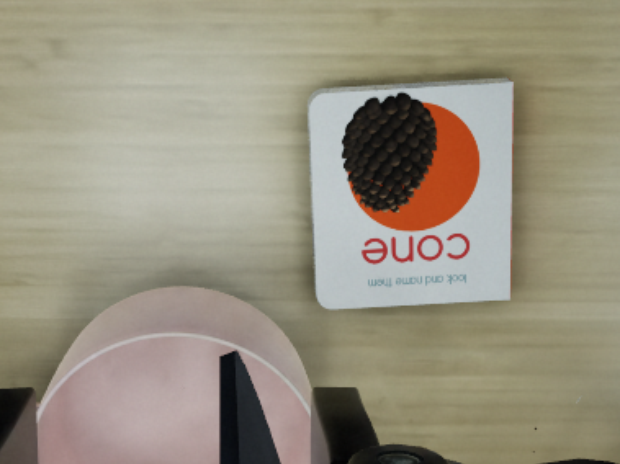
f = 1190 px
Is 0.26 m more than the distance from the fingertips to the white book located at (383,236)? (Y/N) N
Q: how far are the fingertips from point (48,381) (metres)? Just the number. 0.398
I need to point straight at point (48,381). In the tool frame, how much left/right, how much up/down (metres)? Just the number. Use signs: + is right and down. -0.081, 0.090
